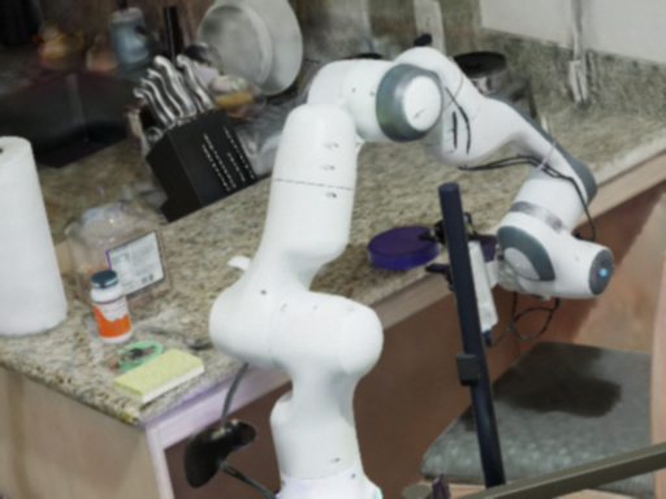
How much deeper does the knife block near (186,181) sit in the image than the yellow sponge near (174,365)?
0.69 meters
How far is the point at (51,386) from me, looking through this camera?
3.40 meters
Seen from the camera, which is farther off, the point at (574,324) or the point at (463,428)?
The point at (574,324)
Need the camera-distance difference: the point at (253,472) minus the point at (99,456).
0.63 meters
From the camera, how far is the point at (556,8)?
4.05 meters
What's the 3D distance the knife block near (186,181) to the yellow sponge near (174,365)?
0.75 meters
